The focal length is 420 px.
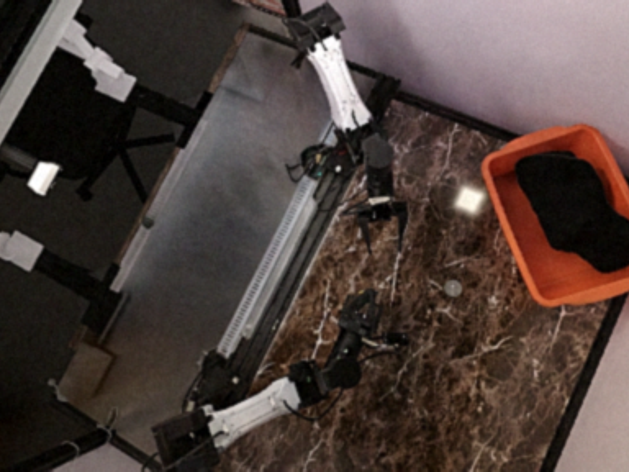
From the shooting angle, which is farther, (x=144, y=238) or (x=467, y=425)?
(x=144, y=238)

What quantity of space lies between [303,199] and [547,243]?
2.093 feet

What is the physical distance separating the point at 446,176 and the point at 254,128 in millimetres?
559

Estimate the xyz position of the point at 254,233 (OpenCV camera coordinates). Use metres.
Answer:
(-0.166, -0.007, 1.175)

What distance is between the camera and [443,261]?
107.7cm

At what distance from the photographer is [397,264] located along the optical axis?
1.096 meters

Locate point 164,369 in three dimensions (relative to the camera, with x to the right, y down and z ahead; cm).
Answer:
(-40.8, 36.3, 115.7)

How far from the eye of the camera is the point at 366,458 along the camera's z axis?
103.3 cm

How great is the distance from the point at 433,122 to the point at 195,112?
68.8 centimetres

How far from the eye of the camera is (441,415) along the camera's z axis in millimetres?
1018

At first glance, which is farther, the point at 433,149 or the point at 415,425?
the point at 433,149

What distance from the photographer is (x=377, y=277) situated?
109.9cm

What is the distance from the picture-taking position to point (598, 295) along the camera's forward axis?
35.54 inches

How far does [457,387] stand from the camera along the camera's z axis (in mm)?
1022

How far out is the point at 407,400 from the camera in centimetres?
103.8

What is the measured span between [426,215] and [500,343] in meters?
0.365
